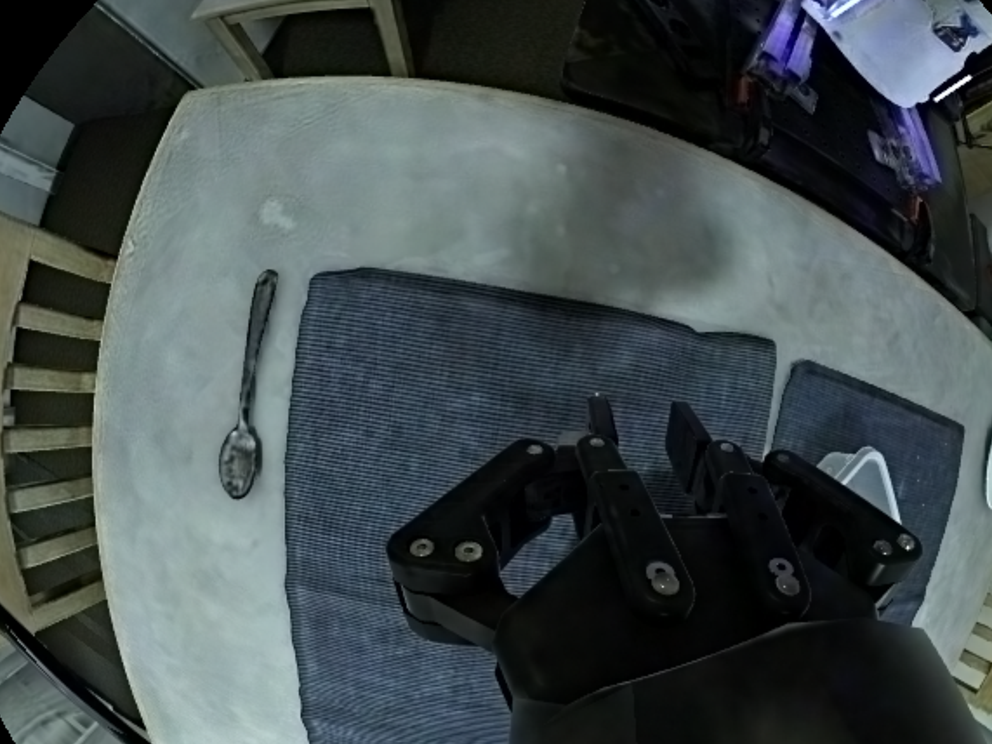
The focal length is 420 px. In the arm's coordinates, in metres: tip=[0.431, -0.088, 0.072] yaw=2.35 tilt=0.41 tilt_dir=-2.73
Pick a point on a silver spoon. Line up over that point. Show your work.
Silver spoon: pixel (244, 452)
Where the gripper would land: (584, 405)
Gap right in the picture ≈ -0.230 m
Gap up in the picture ≈ -0.039 m
Picture right, in the arm's axes = (cos(yaw), sin(yaw)) = (cos(2.35), sin(2.35)) = (-0.703, 0.711)
Picture up, in the arm's axes = (-sin(yaw), cos(yaw)) = (-0.711, -0.703)
Move = gap right × picture right + gap up × picture up = -0.230 × (-0.703, 0.711) + (-0.039) × (-0.711, -0.703) = (0.189, -0.136) m
Goal = tip + move = (0.431, -0.088) + (0.189, -0.136) = (0.620, -0.224) m
Distance to move = √(0.189² + (-0.136)²) = 0.233 m
Lined up already (within 0.02 m)? 0.233 ≥ 0.02, so no
